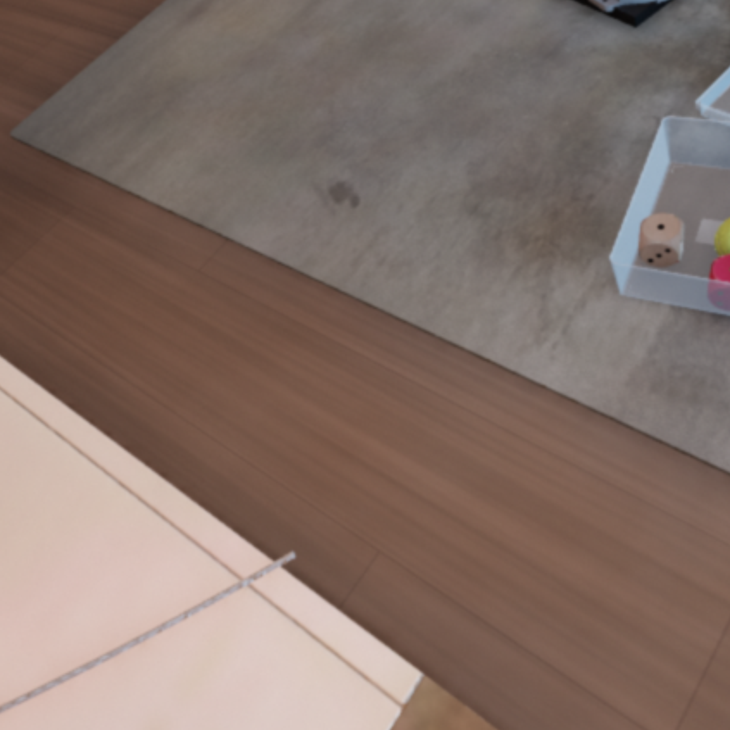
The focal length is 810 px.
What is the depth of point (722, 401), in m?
0.89
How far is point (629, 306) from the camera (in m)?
0.99
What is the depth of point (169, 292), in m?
1.22
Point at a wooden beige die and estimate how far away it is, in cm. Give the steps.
Pixel: (663, 235)
Edge pixels: (660, 212), (660, 267)
Apparent size = 267 - 212 = 55 px
Physical size ~ 6.8 cm
Distance from the camera = focal length * physical size / apparent size = 810 * 6.8 / 55 = 100.1 cm
